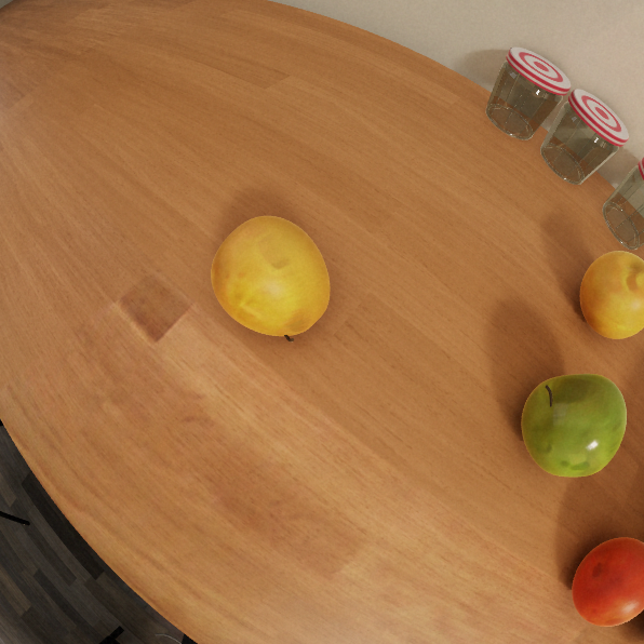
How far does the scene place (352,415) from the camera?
0.802 ft

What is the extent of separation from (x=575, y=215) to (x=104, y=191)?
1.740 ft

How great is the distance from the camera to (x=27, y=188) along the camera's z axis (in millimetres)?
295

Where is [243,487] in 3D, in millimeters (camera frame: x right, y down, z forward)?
(-54, 114, 221)

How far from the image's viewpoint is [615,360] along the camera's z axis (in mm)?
278

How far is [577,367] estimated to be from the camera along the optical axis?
0.271 m

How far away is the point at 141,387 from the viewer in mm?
238

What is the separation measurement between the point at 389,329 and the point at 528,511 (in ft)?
0.637

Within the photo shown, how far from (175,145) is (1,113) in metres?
0.429

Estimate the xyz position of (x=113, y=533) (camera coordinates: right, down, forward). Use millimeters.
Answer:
(-154, 156, 197)

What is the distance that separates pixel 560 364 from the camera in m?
0.271

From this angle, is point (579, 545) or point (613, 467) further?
point (613, 467)

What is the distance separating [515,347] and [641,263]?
148 millimetres

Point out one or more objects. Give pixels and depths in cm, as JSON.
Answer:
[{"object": "yellow fruit", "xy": [258, 281], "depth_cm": 19.8}, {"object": "green apple", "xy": [581, 429], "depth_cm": 17.5}, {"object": "glass jar", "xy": [521, 104], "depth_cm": 32.2}, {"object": "reddish fruit", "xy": [621, 572], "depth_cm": 14.9}]

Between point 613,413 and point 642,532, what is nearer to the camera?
point 613,413

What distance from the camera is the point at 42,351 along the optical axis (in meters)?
0.237

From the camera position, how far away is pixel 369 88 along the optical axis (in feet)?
1.243

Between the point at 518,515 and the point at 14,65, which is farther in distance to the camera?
the point at 14,65
